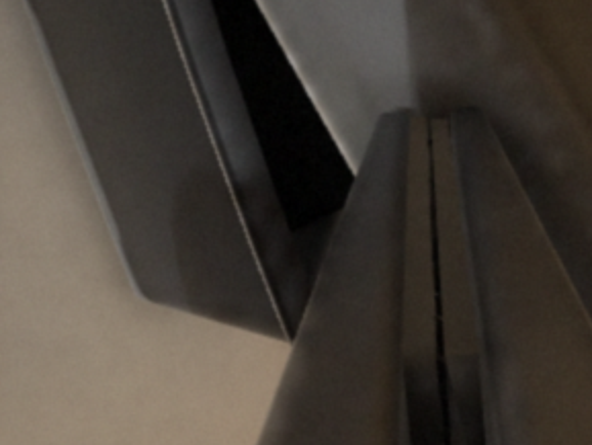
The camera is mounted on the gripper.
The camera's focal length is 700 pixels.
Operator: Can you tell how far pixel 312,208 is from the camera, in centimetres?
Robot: approx. 26.0 centimetres
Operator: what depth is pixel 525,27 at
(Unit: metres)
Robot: approx. 0.082 metres
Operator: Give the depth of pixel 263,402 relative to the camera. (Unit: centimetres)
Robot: approx. 25.1 centimetres
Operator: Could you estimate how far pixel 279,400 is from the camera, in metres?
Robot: approx. 0.038 metres
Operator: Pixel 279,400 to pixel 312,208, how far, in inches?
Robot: approx. 8.8 inches
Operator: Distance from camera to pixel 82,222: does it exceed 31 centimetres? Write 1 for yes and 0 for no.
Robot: 0
